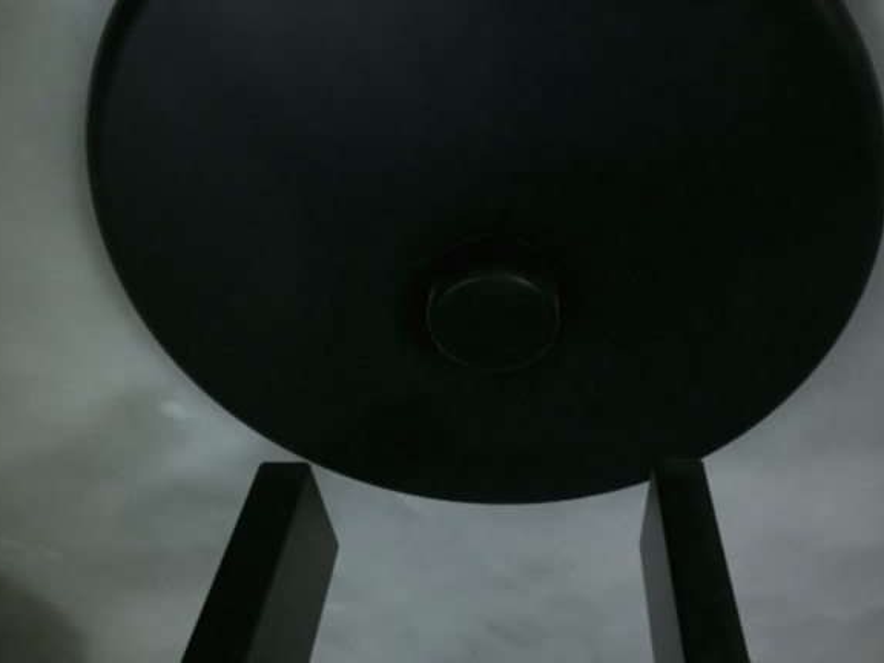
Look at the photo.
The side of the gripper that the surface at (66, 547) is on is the left.
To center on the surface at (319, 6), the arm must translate left.
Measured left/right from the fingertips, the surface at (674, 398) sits 40 millimetres to the right.
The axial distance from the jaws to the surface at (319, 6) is 49 millimetres.
